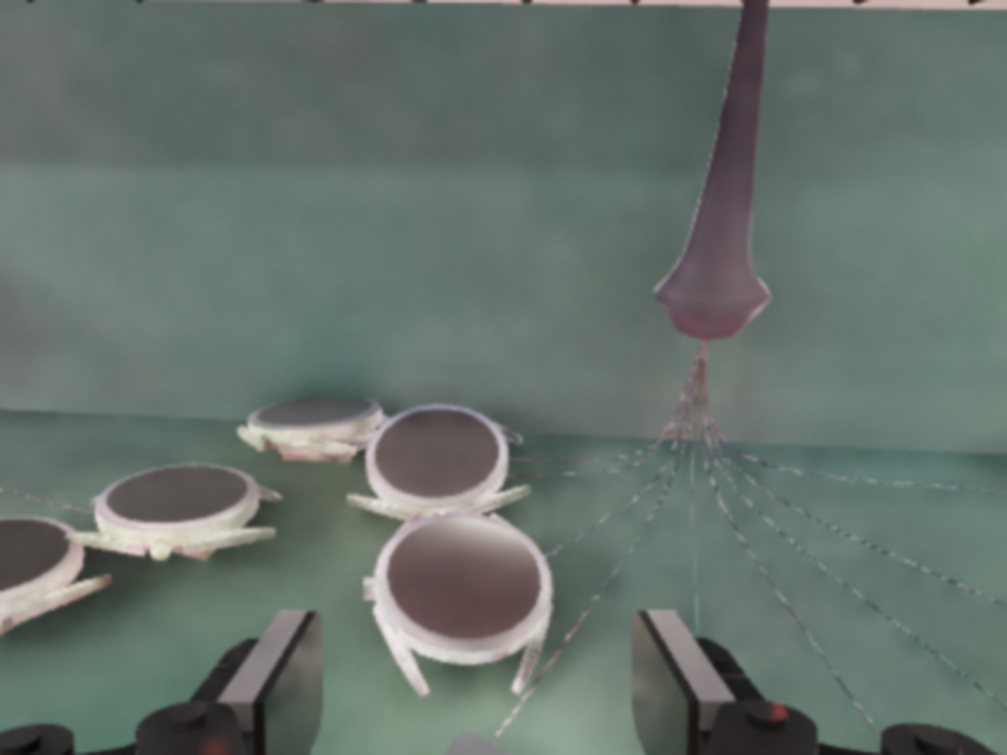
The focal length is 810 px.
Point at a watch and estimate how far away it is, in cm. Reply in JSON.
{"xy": [431, 561], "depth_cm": 21.4}
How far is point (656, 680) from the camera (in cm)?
12.8
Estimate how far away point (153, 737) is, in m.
0.100
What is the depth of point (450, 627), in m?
0.197
